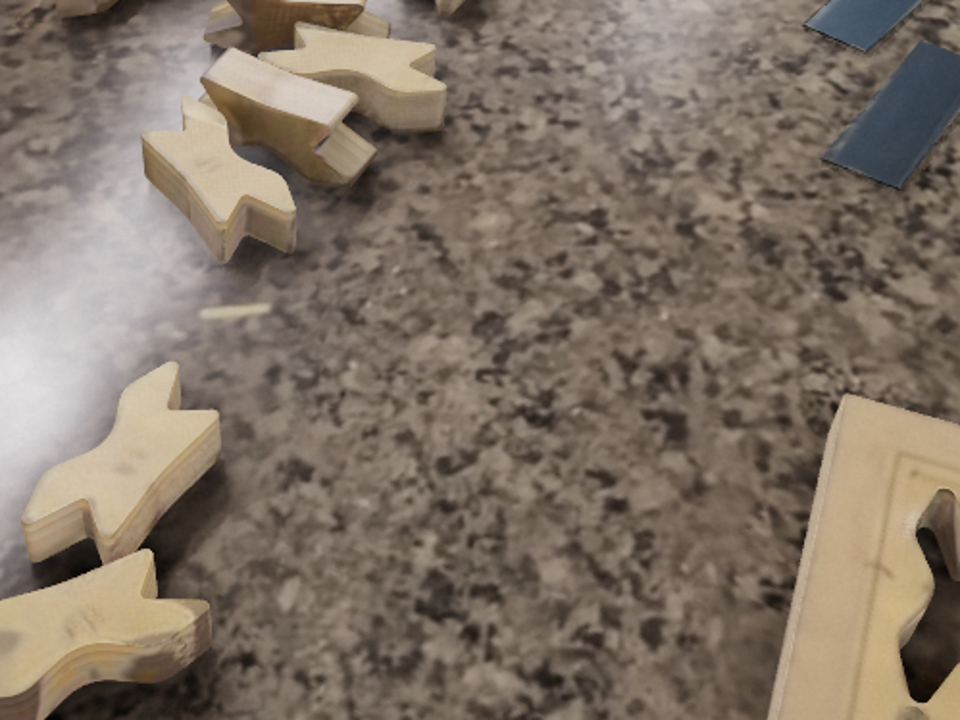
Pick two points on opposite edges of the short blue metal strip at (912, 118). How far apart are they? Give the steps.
True size ≈ 2.6 cm
Edges: (877, 92), (938, 139)
Size in pixels = √((938 - 877)² + (139 - 92)²) = 77 px
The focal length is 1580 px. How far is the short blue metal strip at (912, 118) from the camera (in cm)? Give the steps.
Depth = focal length · true size / size in pixels = 1580 · 2.6 / 77 = 53.4 cm
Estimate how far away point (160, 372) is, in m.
0.405
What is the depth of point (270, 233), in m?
0.456
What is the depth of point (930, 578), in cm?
36.4
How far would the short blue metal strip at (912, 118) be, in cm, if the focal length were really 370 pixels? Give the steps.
Depth = focal length · true size / size in pixels = 370 · 2.6 / 77 = 12.5 cm
